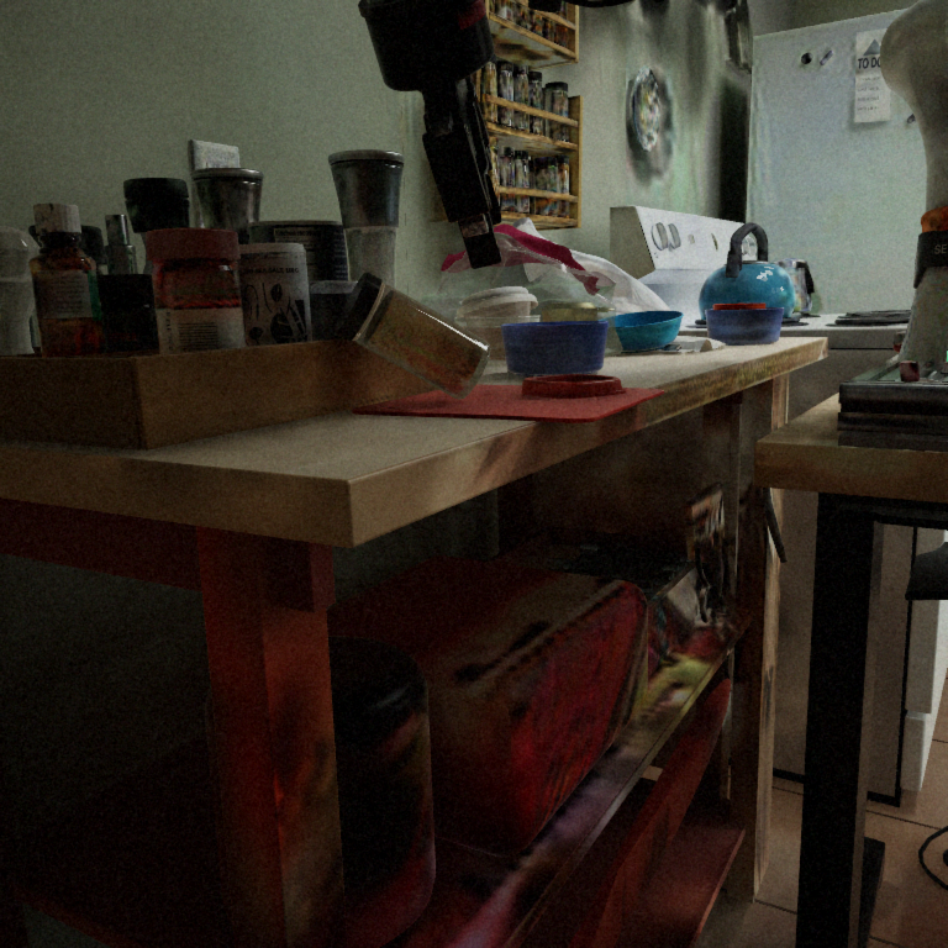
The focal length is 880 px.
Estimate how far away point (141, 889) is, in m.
0.74
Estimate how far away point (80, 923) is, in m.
0.71
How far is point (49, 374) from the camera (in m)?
0.52
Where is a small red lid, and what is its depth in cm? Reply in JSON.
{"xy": [564, 385], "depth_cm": 64.8}
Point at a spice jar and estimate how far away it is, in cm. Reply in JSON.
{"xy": [441, 357], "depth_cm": 62.9}
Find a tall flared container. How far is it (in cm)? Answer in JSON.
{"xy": [364, 240], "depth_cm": 73.9}
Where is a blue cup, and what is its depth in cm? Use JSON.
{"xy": [732, 331], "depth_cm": 123.8}
